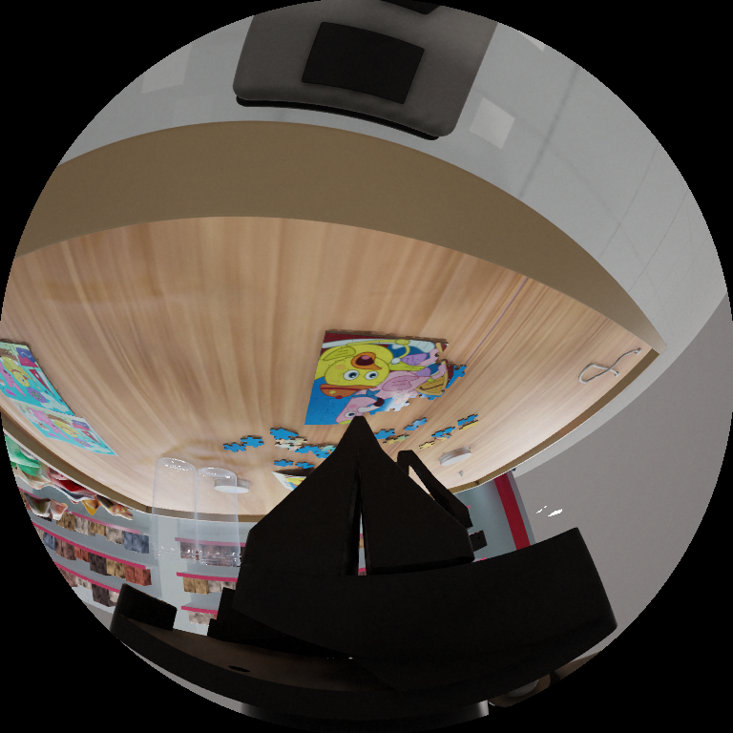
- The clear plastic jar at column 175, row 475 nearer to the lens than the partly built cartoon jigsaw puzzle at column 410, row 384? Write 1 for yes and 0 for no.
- 0
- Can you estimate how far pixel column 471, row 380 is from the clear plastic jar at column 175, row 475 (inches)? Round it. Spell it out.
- twelve inches
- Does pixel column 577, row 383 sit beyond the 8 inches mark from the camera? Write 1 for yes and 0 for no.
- 1
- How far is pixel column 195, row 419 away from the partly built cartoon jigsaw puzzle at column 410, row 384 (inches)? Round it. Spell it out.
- seven inches
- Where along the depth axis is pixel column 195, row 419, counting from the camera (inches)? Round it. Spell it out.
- seven inches
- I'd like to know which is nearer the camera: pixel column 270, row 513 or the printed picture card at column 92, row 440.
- pixel column 270, row 513
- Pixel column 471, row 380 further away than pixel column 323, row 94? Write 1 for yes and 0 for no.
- 0
